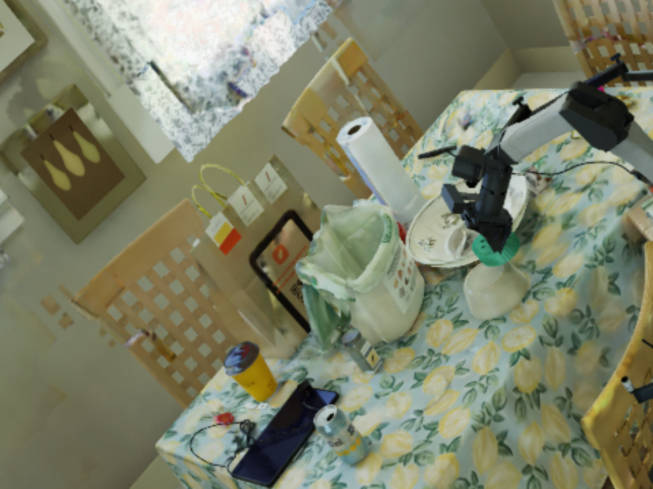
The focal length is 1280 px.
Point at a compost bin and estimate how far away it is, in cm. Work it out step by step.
Position in the image: (366, 275)
Edges: (341, 205), (377, 343)
Apparent span = √((377 − 341)² + (343 − 205)²) = 143 px
Physical span ≈ 33.0 cm
Depth = focal length × physical span / apparent span = 1280 × 33.0 / 143 = 295.4 cm
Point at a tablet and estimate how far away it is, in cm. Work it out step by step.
Position in the image: (269, 455)
Edges: (249, 482), (321, 389)
Apparent span = √((321 − 249)² + (482 − 389)²) = 118 px
Physical span ≈ 26.0 cm
Depth = focal length × physical span / apparent span = 1280 × 26.0 / 118 = 282.0 cm
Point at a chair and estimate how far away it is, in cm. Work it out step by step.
Position in the image: (186, 217)
Edges: (126, 248), (227, 349)
Apparent span = √((227 − 126)² + (349 − 248)²) = 143 px
Physical span ≈ 41.5 cm
Depth = focal length × physical span / apparent span = 1280 × 41.5 / 143 = 371.5 cm
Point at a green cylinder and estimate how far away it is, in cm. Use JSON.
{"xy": [510, 247], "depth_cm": 276.5}
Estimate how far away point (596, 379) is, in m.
2.787
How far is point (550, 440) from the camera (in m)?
2.665
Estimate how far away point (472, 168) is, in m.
2.664
